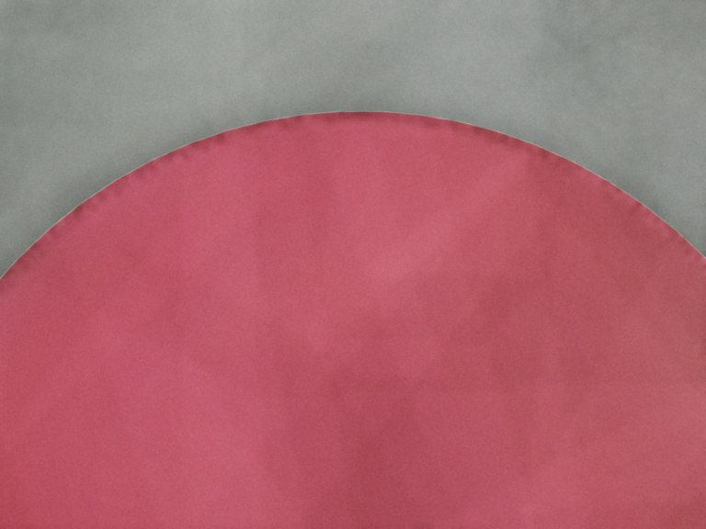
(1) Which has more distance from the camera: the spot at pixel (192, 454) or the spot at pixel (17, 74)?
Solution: The spot at pixel (17, 74)
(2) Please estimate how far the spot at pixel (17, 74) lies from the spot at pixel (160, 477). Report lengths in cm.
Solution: 8.9 centimetres
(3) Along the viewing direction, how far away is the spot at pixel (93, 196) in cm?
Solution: 9.2 centimetres
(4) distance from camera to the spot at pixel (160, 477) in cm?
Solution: 8.0 centimetres
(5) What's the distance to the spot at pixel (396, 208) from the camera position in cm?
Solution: 9.1 centimetres
